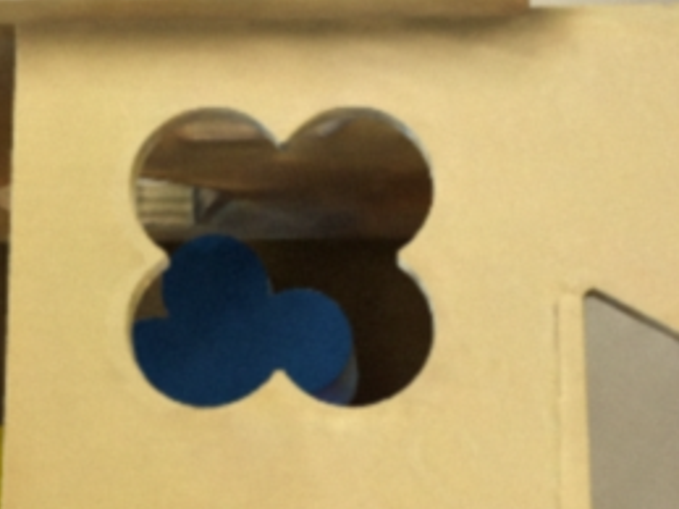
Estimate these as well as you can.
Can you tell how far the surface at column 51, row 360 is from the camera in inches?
approximately 8.3 inches

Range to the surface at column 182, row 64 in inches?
approximately 8.6 inches

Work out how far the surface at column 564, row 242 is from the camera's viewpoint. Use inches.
approximately 8.3 inches

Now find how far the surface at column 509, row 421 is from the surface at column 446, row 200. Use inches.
approximately 1.1 inches

